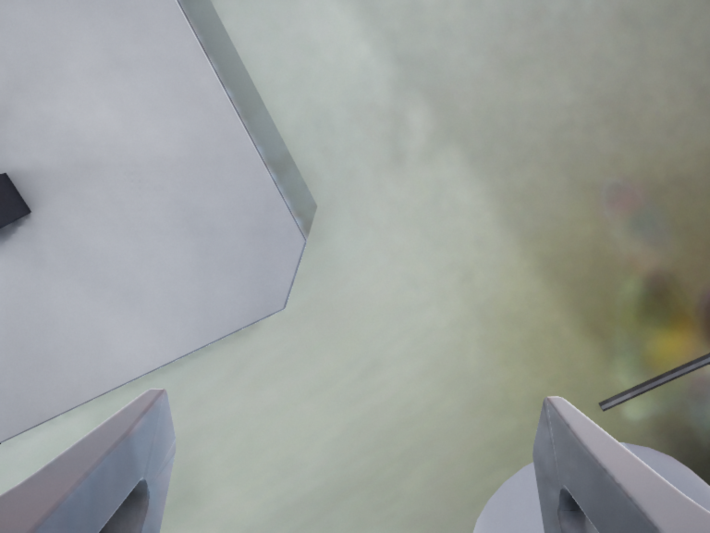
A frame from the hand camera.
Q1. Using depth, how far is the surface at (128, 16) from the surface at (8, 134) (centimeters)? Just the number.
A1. 18.7

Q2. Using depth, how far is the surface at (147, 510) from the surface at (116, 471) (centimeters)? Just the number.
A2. 1.6

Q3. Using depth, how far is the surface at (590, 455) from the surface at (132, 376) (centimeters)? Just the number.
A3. 76.4

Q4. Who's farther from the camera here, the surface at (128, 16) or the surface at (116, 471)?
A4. surface at (128, 16)

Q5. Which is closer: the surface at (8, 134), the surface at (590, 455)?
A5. surface at (590, 455)

